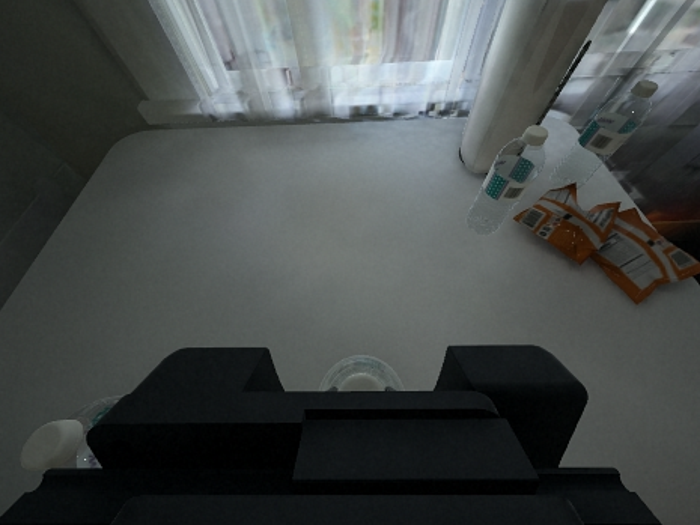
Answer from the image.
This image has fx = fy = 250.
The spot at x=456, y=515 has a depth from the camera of 0.026 m.
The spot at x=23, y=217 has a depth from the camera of 0.774 m.
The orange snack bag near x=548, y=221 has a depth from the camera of 0.438 m.
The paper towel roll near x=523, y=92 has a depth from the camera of 0.413 m.
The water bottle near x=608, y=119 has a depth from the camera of 0.403 m.
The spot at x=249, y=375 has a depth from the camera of 0.045 m.
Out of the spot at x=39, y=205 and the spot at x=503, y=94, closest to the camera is the spot at x=503, y=94.
